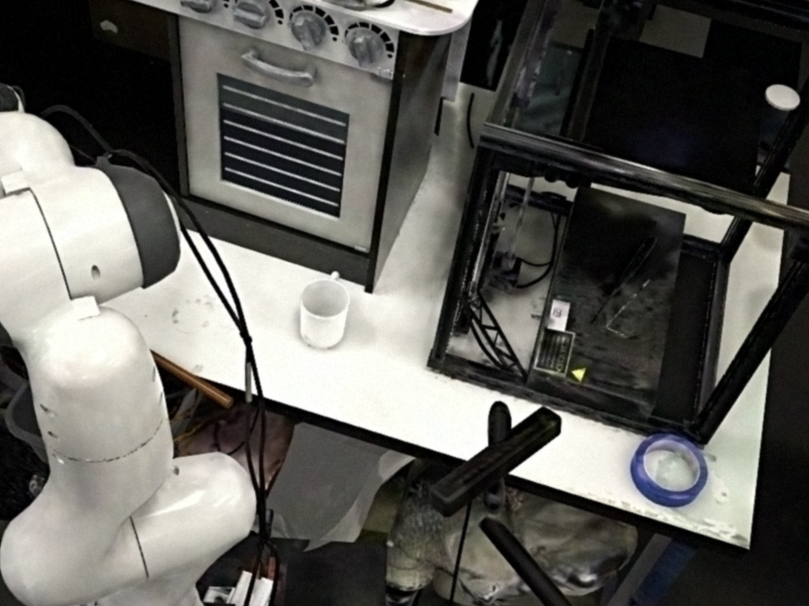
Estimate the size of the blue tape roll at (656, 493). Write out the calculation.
Actual size ~ 10.1 cm
Opposite edges: (637, 449), (700, 491)
Size in pixels = sqrt((700 - 637)**2 + (491 - 449)**2) = 76 px
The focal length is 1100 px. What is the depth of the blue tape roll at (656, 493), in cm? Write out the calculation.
Distance from the camera = focal length * actual size / size in pixels = 1100 * 10.1 / 76 = 146.2 cm
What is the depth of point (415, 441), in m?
1.533
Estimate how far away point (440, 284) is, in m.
1.706
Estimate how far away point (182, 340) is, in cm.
159.5
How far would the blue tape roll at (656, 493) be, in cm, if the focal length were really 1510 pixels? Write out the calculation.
Distance from the camera = focal length * actual size / size in pixels = 1510 * 10.1 / 76 = 200.7 cm
